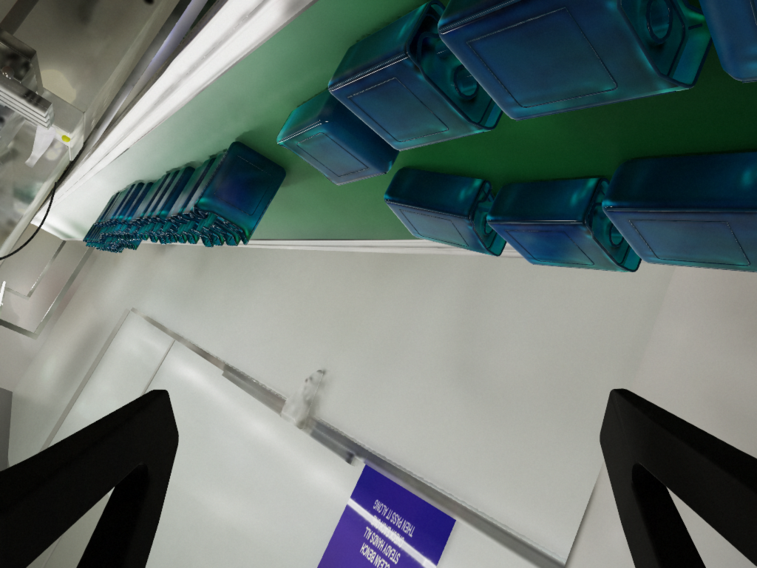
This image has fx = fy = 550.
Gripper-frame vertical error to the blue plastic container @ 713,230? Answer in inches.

Down by 3.0 inches.

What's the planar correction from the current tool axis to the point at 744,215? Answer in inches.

Right by 9.1 inches / down by 2.2 inches.

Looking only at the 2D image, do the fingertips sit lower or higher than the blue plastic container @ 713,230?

Lower.

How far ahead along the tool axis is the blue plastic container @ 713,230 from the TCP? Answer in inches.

Approx. 10.7 inches.

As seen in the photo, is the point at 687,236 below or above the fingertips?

Above.

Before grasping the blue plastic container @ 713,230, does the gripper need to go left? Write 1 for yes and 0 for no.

0

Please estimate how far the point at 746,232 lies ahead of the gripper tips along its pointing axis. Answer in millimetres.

Approx. 258 millimetres.

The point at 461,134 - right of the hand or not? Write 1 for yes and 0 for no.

1

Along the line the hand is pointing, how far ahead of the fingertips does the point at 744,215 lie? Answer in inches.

Approx. 9.8 inches.

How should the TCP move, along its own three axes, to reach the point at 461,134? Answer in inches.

Right by 2.3 inches / down by 1.0 inches / forward by 13.3 inches.

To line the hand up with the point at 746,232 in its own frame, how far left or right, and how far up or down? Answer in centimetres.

Right by 24.3 centimetres / down by 7.1 centimetres.

